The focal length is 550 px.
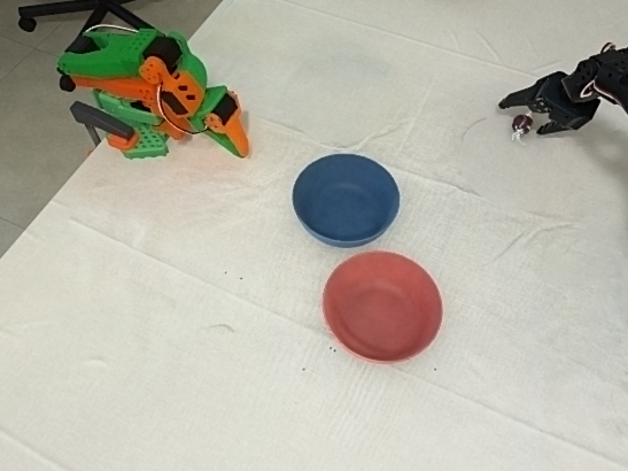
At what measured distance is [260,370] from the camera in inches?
23.50

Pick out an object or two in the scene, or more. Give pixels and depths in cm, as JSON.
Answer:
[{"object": "pink bowl", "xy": [365, 317], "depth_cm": 62.4}, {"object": "blue bowl", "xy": [364, 201], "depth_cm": 70.2}]

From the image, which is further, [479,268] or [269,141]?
[269,141]

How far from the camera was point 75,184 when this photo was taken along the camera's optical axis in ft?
2.350

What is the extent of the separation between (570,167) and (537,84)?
0.122m

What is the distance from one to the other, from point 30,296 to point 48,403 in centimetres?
13.0

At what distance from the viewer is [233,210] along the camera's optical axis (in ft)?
2.288

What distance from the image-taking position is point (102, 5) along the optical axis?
1.842 meters

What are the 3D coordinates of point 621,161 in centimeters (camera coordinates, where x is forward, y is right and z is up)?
(74.0, 40.8, 10.0)

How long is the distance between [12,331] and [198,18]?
1656mm

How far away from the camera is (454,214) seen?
69.7 cm

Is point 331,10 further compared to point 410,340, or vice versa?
point 331,10

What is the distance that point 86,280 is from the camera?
0.648 metres

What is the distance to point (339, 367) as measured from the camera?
23.60 inches

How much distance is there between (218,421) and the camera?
571 mm

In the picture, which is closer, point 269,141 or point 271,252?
point 271,252

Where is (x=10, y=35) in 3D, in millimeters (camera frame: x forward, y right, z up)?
(1953, -1092, 724)

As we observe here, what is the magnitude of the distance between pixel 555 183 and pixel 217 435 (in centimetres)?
51.5
